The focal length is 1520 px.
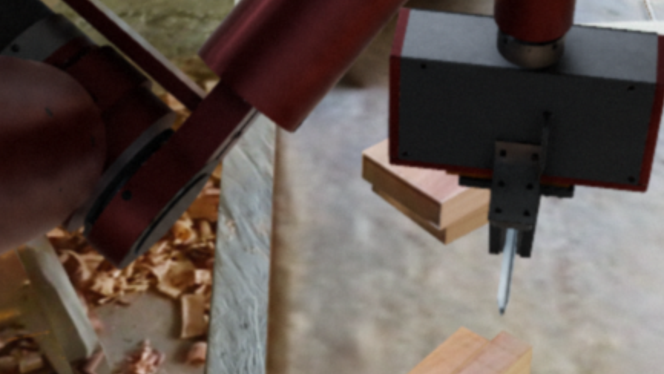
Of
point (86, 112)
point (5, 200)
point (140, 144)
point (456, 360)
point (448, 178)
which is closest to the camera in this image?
point (5, 200)

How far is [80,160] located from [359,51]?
6.38 inches

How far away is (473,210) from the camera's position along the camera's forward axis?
40.13 inches

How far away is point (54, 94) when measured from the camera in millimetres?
667

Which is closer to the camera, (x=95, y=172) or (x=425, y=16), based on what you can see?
(x=95, y=172)

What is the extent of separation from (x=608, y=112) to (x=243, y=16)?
0.689ft

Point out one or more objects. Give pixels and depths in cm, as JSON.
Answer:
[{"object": "pen", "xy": [508, 250], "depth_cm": 91.8}]

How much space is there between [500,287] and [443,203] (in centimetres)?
11.5

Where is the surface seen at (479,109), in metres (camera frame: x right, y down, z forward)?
(0.081, -0.043, 0.834)

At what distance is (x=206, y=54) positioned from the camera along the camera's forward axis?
75.5cm

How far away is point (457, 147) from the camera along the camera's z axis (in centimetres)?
85.8

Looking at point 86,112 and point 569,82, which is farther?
point 569,82

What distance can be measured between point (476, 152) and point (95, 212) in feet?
0.733

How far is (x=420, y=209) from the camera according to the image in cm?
101.1

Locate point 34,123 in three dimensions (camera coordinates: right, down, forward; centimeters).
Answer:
(-12.1, -2.6, 63.0)

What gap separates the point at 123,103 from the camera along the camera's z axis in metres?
0.755

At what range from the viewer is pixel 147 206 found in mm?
743

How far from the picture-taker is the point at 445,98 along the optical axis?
83.3 cm
